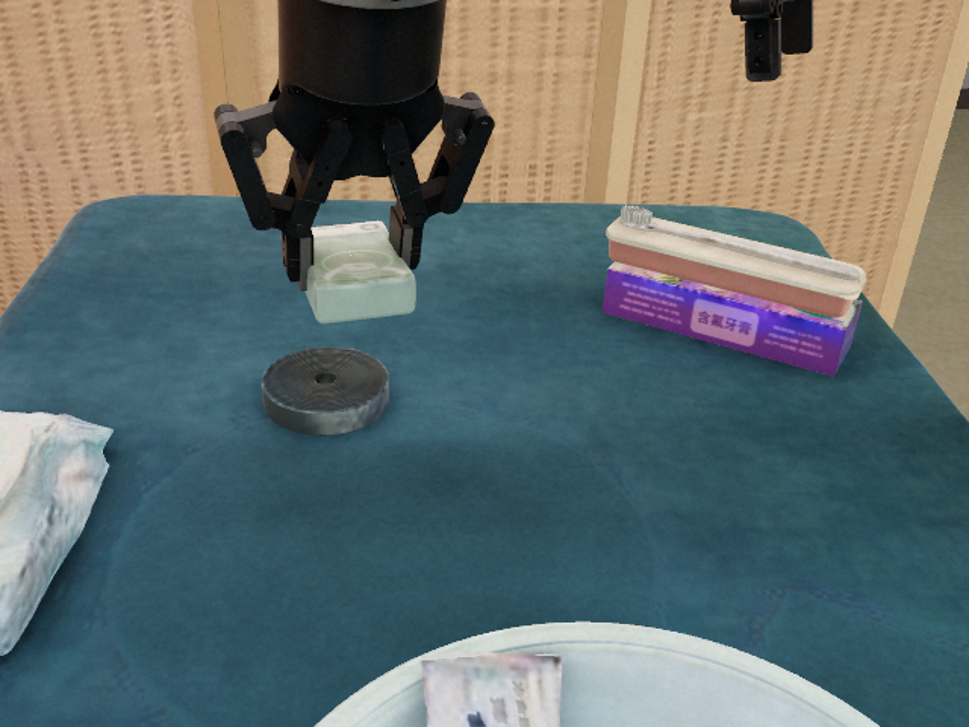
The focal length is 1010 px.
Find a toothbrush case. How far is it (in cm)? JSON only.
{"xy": [827, 306], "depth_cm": 74.1}
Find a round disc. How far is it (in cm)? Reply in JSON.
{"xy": [355, 394], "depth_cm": 67.0}
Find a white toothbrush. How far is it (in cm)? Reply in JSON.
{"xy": [629, 218], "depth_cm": 80.2}
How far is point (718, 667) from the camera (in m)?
0.395
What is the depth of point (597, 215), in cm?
100.1
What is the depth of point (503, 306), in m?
0.826
